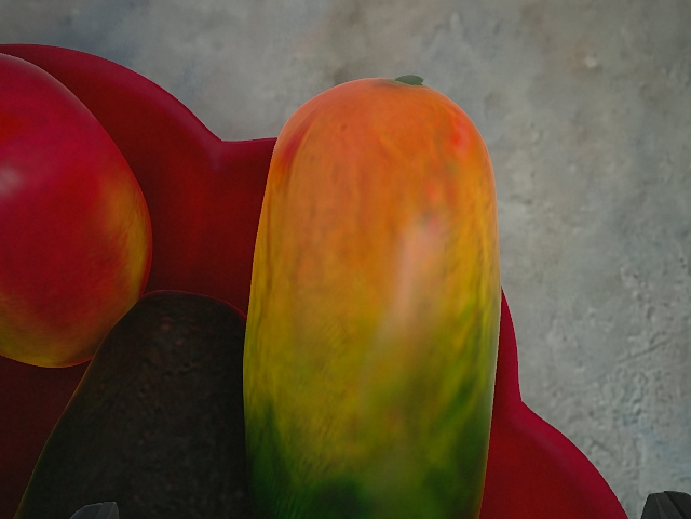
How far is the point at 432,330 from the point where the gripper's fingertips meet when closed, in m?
0.042

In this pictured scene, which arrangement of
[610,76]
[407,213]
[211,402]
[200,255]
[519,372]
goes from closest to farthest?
[407,213] < [211,402] < [200,255] < [519,372] < [610,76]

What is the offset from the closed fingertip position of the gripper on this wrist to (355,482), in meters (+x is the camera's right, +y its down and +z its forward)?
(-0.003, 0.004, 0.038)

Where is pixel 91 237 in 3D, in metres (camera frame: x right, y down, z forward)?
(-0.050, -0.004, 0.153)

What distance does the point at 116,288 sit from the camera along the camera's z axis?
0.538 feet

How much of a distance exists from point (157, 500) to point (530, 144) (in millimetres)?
154

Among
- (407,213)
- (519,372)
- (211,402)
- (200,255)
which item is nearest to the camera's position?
(407,213)

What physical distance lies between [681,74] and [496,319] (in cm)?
15.4

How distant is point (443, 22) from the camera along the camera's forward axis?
24.5 centimetres

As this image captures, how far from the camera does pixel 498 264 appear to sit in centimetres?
14.3

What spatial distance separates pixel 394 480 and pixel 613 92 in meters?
0.162

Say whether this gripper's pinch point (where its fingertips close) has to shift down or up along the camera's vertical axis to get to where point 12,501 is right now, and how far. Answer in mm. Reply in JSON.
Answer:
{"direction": "down", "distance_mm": 23}

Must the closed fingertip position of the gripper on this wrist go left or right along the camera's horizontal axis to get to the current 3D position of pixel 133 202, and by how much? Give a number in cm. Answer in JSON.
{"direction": "left", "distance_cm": 5.0}

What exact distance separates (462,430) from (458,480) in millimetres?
10

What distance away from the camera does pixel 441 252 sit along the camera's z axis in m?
0.130

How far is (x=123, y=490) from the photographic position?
148 millimetres

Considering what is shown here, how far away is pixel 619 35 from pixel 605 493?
156 mm

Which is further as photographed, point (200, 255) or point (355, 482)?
point (200, 255)

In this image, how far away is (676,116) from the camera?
0.814ft

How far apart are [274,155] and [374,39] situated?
0.113 m

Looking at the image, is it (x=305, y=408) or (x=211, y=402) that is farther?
(x=211, y=402)

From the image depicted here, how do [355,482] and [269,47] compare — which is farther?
[269,47]

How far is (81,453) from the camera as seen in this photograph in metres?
0.153

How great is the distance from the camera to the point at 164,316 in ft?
0.553

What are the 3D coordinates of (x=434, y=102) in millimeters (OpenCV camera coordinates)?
(15, -27, 132)

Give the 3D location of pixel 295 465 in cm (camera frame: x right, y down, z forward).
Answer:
(-0.9, 3.8, 14.4)

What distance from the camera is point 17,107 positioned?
0.138 m
